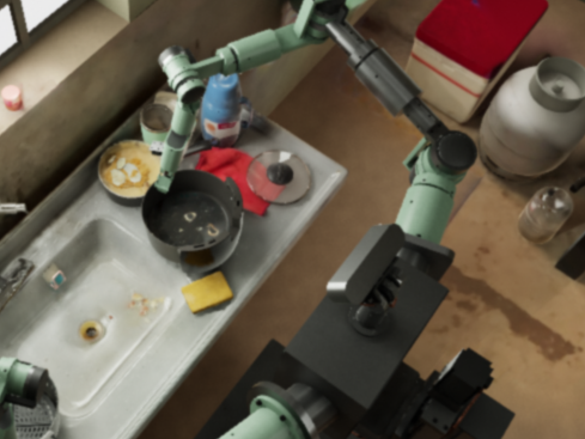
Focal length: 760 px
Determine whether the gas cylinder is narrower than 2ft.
yes

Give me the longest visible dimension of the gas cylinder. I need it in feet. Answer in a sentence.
I'd put the gas cylinder at 1.7ft.

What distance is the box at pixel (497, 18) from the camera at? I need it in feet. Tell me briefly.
Roughly 10.0ft from the viewpoint.

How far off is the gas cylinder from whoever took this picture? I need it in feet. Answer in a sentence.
Its depth is about 9.2ft.

